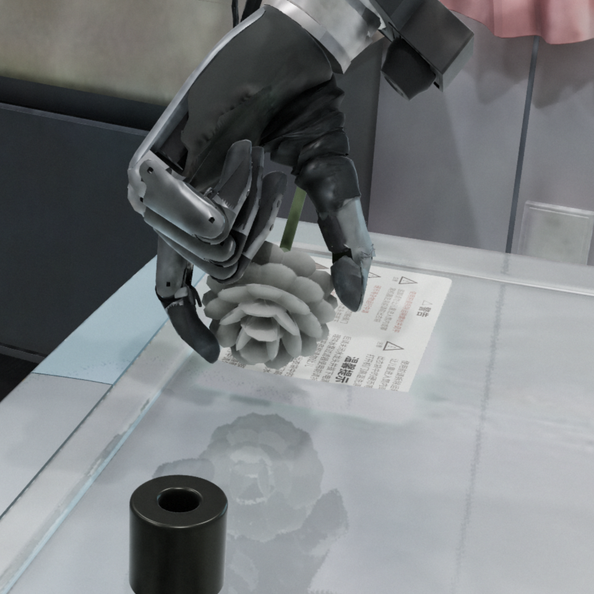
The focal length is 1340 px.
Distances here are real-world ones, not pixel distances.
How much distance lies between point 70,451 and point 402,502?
129mm

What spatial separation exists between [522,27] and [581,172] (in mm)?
249

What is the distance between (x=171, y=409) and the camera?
0.557 m

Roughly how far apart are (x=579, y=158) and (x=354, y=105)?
0.330 meters

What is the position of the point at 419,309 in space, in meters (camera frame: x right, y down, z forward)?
(0.060, 0.006, 0.659)

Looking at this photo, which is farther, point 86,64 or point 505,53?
point 505,53

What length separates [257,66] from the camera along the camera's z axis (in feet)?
1.640

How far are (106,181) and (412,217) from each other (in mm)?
578

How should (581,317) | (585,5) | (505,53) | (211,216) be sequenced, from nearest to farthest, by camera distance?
(211,216) < (581,317) < (585,5) < (505,53)

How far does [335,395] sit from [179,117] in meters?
0.140

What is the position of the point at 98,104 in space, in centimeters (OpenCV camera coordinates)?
(-24.4, -23.5, 164.5)

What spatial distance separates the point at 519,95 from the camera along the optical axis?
6.280ft

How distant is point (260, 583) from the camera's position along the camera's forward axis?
0.454 meters

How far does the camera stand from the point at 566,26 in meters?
1.751

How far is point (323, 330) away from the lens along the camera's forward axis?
0.558 m

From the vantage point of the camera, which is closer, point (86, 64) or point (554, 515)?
point (554, 515)

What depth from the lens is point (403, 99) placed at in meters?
1.986

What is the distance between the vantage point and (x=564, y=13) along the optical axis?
1.747m

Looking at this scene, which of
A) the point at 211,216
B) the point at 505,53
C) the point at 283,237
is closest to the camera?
the point at 211,216

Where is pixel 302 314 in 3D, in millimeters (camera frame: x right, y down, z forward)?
(2, 7, 540)

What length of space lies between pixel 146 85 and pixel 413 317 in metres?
0.965

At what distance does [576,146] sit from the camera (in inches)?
75.16

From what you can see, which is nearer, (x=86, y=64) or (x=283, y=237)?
(x=283, y=237)
